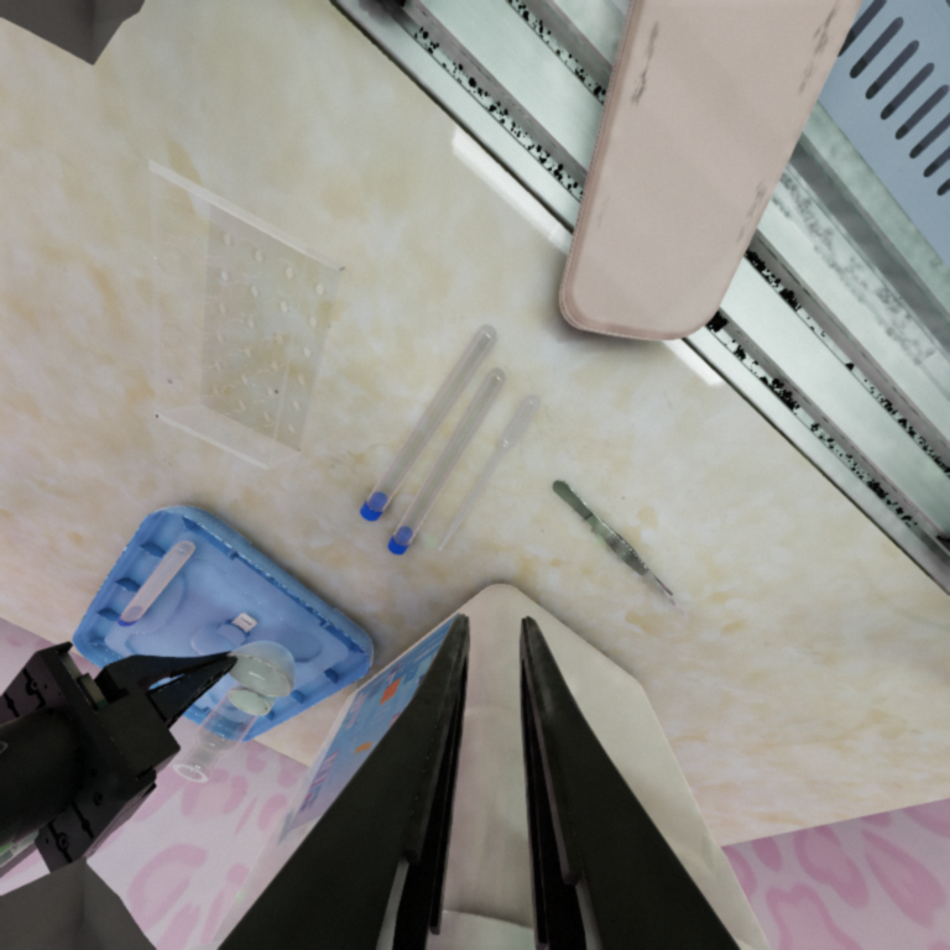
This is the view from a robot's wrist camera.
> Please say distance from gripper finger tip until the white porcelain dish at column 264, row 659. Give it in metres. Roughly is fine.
0.25 m
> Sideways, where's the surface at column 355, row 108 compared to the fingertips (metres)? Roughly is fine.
0.08 m left
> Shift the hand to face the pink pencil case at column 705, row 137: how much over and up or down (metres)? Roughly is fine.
0.07 m right and 0.16 m up
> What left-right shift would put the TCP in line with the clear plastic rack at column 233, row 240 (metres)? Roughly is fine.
0.13 m left
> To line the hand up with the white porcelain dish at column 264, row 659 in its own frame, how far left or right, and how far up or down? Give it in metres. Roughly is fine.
0.19 m left and 0.15 m down
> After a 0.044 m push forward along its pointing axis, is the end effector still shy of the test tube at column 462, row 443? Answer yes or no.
Yes
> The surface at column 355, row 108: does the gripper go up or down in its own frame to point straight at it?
Up
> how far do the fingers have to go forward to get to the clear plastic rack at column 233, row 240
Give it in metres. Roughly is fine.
0.10 m
